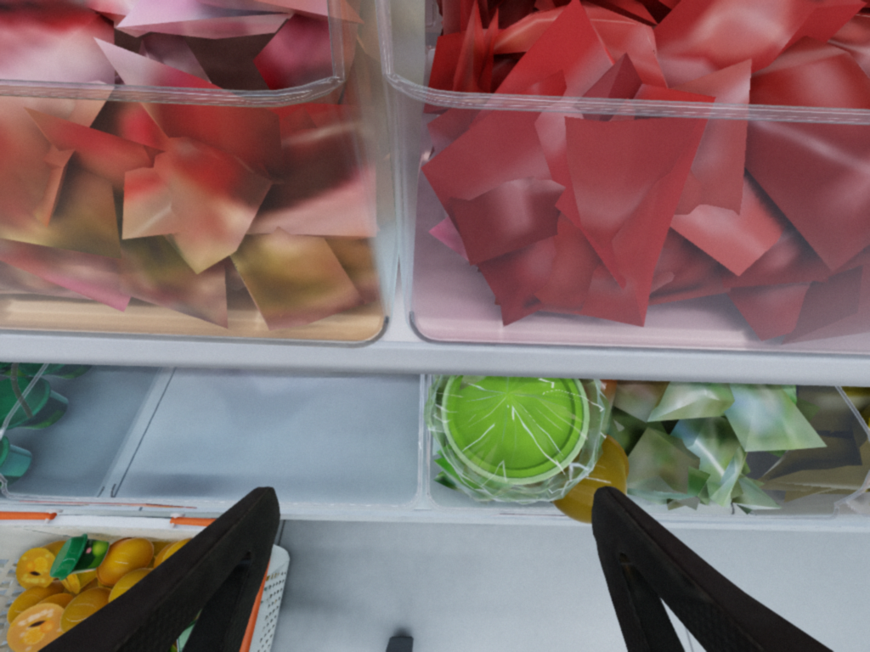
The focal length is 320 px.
What advance is still needed to bring the fingertips level with the point at [741, 387]? Use cm. Round it. about 13 centimetres
What is the current distance between the fingertips and the point at [729, 14]? Use cm. Round it. about 18 centimetres
How much up-down offset separates the point at [659, 362] from the TCP's approach line in the tool frame? Use cm. Round it. up: 1 centimetre
My fingers vs the point at [741, 387]: how far apart, left to right? Use cm. Round it. right: 23 centimetres
How far must you still advance to be level with the point at [659, 362]? Use cm. Round it. about 6 centimetres
